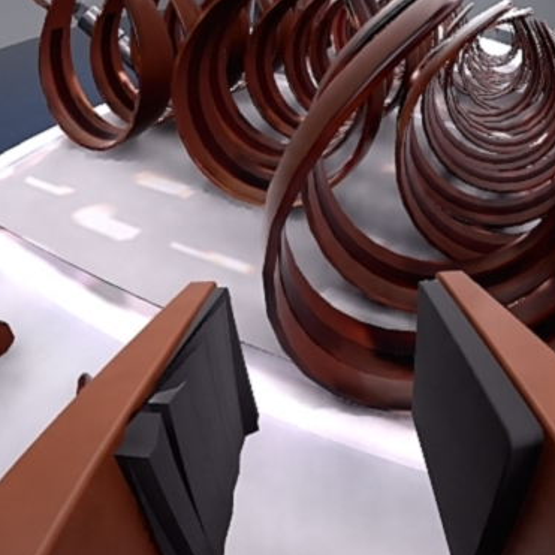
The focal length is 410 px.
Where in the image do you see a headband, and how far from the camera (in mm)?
[308,341], 144 mm

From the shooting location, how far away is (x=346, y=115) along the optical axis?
3.31 inches

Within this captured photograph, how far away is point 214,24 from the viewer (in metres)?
0.22

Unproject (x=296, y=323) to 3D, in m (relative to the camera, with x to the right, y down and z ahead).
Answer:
(0.007, 0.016, 0.140)

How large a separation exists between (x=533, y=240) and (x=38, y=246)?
0.28m

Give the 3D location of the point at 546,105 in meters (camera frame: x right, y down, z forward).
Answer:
(0.298, -0.195, 0.363)

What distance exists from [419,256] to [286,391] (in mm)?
122

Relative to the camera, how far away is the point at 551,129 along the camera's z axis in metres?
0.30

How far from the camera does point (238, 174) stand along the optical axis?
0.27m

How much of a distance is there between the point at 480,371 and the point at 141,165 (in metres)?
0.31

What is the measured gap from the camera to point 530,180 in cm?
28.4

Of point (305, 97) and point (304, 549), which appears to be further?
point (305, 97)

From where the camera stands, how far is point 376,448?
147mm

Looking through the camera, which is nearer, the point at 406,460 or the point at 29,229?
the point at 406,460

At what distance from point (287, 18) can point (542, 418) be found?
46.8 cm

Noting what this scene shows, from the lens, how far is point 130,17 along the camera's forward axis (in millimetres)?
229

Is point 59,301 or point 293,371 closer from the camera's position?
point 293,371

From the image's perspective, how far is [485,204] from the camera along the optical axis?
27.4 cm
